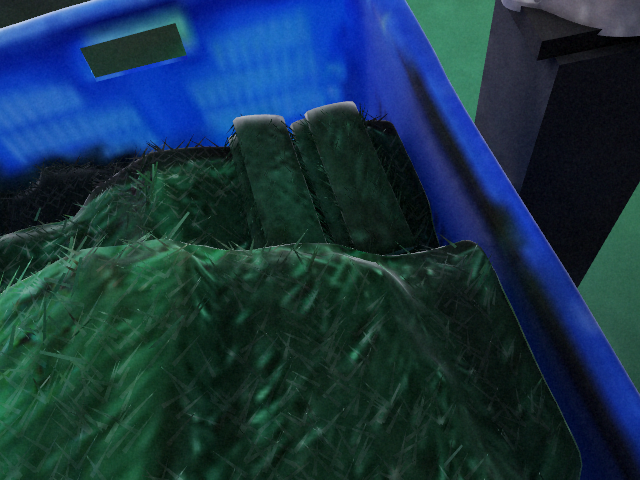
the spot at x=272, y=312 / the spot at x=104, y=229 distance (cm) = 21.9
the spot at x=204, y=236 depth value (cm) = 41.3
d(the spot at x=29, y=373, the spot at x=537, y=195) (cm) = 53.5
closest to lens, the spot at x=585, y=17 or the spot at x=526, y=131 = spot at x=585, y=17
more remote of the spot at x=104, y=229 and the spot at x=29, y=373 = spot at x=104, y=229
